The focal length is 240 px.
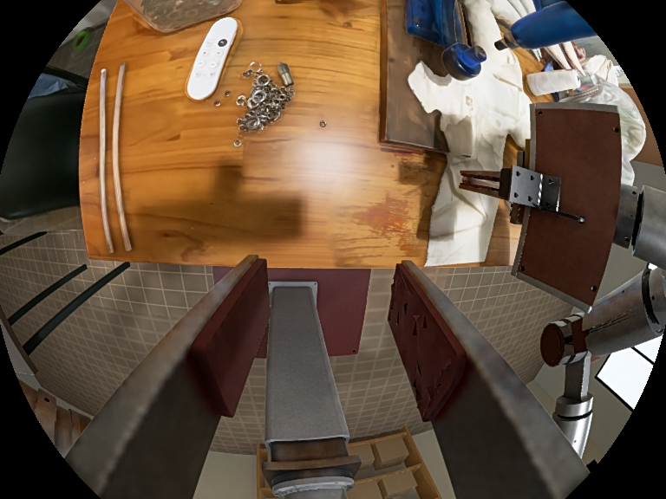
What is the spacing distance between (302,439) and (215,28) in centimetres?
59.4

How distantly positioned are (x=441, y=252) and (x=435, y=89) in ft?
0.774

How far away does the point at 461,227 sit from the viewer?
327 millimetres

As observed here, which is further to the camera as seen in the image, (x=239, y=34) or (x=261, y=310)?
(x=239, y=34)

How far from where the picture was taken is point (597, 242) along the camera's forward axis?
87 mm

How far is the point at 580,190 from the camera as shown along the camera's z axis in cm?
9.7

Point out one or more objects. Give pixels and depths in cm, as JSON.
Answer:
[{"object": "thin rod", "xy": [111, 249], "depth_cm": 23.5}, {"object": "white thread cone", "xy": [543, 87], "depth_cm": 23.6}, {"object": "blue eyelet press", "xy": [440, 23], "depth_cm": 18.1}, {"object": "white remote control", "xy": [207, 70], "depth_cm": 18.9}]

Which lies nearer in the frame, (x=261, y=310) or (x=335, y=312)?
(x=261, y=310)

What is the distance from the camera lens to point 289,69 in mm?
216

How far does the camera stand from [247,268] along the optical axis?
62 millimetres

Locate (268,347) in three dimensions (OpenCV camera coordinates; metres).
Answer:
(-0.152, 0.231, 0.505)

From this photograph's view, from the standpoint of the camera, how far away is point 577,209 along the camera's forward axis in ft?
0.334

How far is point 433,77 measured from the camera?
0.754 feet

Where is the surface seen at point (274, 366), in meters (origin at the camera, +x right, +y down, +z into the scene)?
(-0.123, 0.246, 0.443)

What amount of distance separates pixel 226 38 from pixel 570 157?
361 mm

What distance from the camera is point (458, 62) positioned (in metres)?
0.171

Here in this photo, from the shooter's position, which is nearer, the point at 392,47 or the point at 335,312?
the point at 392,47

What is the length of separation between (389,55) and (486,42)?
0.607ft
